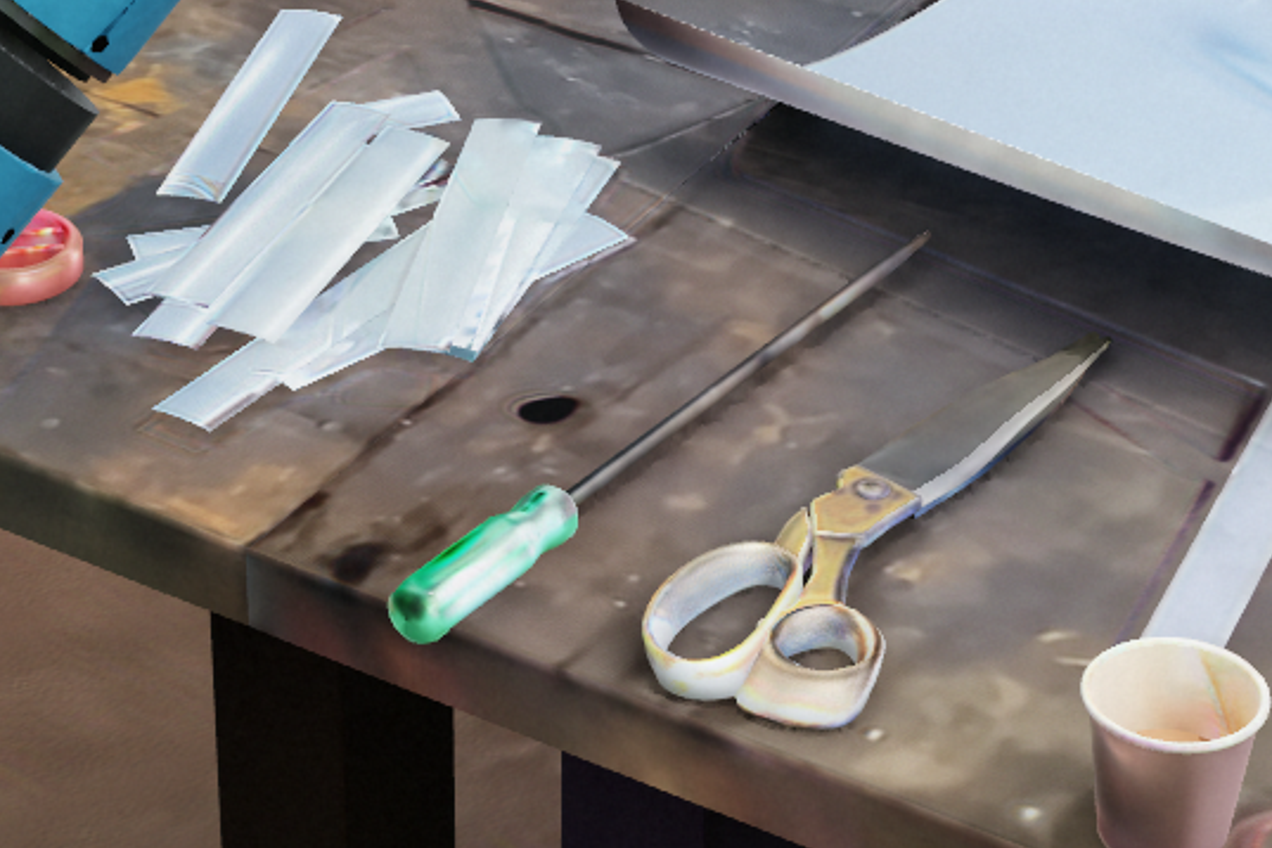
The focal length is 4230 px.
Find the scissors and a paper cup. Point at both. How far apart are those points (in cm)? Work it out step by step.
Scissors: pixel (794, 624), depth ≈ 121.7 cm
Paper cup: pixel (1195, 707), depth ≈ 115.6 cm
Offset in the image plane ≈ 11.0 cm
Depth offset = 121.7 - 115.6 = 6.1 cm
Straight-line distance = √(offset in the image plane² + depth offset²) = √(11.0² + 6.1²) = 12.6 cm
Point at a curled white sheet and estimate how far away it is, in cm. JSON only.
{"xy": [1171, 91], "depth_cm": 151.2}
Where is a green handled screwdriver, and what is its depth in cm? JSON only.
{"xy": [519, 529], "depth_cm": 124.6}
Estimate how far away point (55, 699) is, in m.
2.761
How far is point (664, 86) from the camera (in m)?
1.518
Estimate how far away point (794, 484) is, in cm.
129.8
